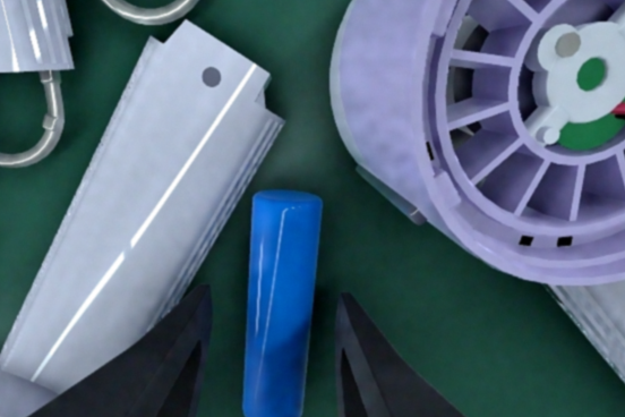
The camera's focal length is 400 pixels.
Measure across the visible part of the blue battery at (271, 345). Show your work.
Physical size ≈ 1.8 cm
Opposite edges: (245, 343), (307, 349)
Size in the image = √((307 − 245)² + (349 − 343)²) = 62 px
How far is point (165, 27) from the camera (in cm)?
10.3
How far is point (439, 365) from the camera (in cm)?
12.8
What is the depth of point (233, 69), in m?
0.094
